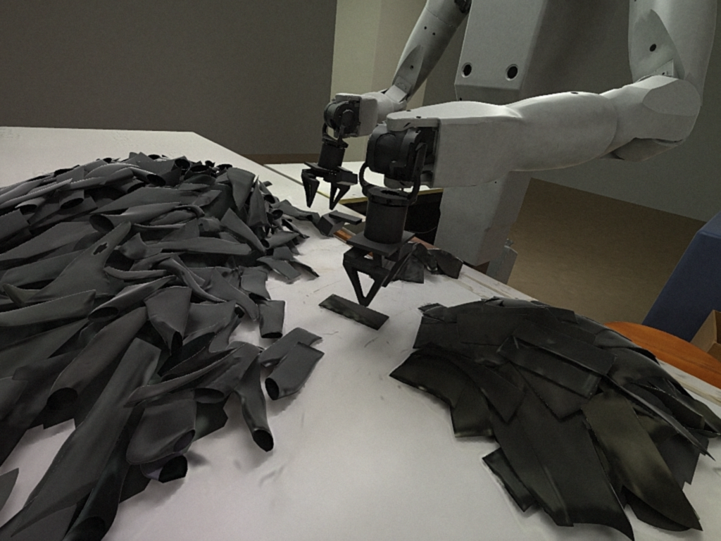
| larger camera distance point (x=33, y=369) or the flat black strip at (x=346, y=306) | the flat black strip at (x=346, y=306) |
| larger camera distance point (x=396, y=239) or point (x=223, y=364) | point (x=396, y=239) |
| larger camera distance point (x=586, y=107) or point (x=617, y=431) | point (x=586, y=107) |
